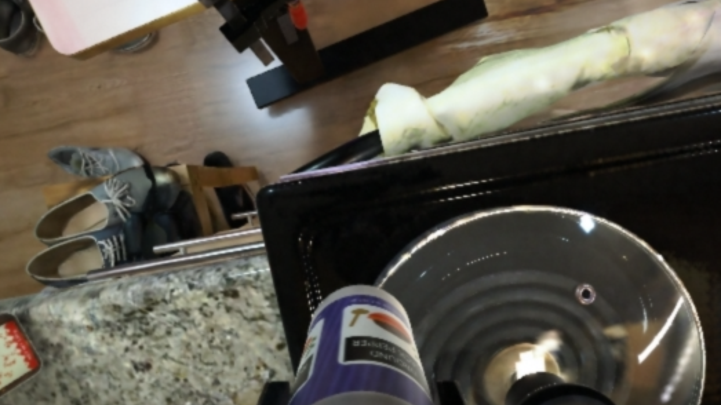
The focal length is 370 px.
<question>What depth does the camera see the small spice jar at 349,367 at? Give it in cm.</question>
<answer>10.1 centimeters</answer>
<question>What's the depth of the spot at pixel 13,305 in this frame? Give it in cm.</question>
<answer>30.4 centimeters</answer>
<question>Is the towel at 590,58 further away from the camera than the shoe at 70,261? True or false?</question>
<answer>false</answer>
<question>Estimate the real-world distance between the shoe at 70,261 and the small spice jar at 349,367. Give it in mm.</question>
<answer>795 millimeters</answer>
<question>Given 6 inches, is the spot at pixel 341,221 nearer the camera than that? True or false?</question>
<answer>false</answer>
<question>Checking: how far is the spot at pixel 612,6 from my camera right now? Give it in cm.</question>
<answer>107.5 centimeters</answer>
